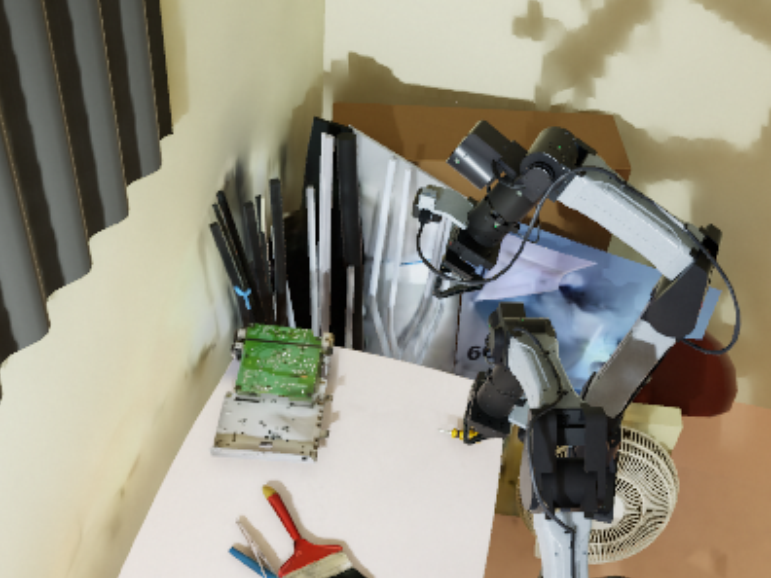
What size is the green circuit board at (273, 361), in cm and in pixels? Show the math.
Real size ≈ 12.3 cm
Opposite edges: (241, 356), (317, 369)
Size in the image = sqrt((317 - 241)^2 + (369 - 356)^2) = 77 px
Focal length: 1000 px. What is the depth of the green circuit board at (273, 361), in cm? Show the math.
Depth = focal length * real size / size in the image = 1000 * 12.3 / 77 = 159.7 cm
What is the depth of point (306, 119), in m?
2.066
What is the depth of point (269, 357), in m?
1.608
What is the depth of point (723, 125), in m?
2.031
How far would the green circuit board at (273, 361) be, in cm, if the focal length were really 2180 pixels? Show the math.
Depth = focal length * real size / size in the image = 2180 * 12.3 / 77 = 348.2 cm
